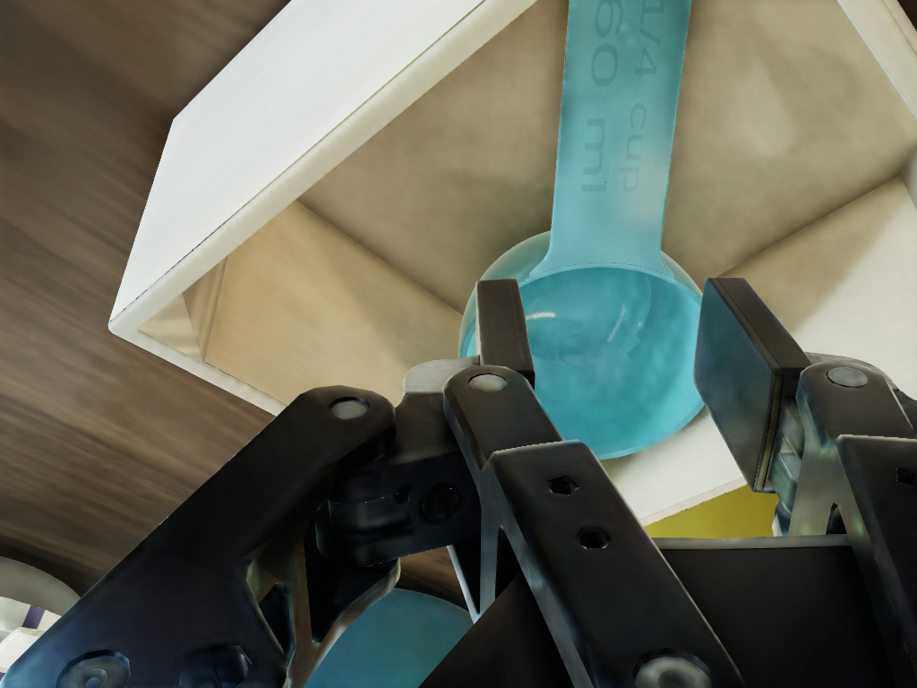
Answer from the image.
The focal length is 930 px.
Input: Work out where to send the fingers, relative to themselves, to reach the point at column 7, row 155.
A. right: 13.0 cm / up: 1.7 cm / forward: 6.2 cm
B. left: 13.0 cm / up: 1.7 cm / forward: 6.2 cm
Output: B
Input: how far the point at column 801, row 298 from gripper fingers
A. 24.6 cm
B. 13.7 cm
C. 4.2 cm
D. 7.6 cm
Output: D
Input: Please say if the point at column 284, row 253 is on the left or right of the tool.
A. right
B. left
Output: B
Input: how far do the fingers have to go forward to get to the point at column 284, row 253
A. 2.8 cm
B. 7.0 cm
C. 4.4 cm
Output: C
